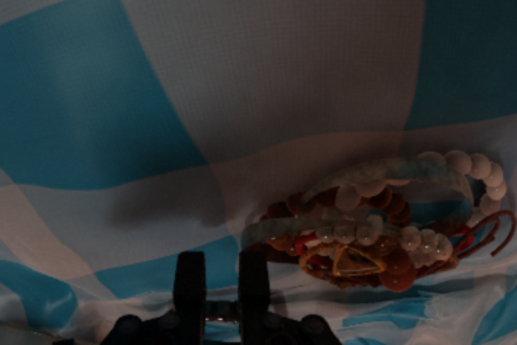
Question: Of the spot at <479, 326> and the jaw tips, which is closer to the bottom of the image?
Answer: the spot at <479, 326>

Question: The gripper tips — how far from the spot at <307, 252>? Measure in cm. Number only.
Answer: 4.0

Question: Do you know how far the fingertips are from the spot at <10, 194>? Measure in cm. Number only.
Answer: 7.2

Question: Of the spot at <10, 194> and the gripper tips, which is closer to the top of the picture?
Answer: the spot at <10, 194>

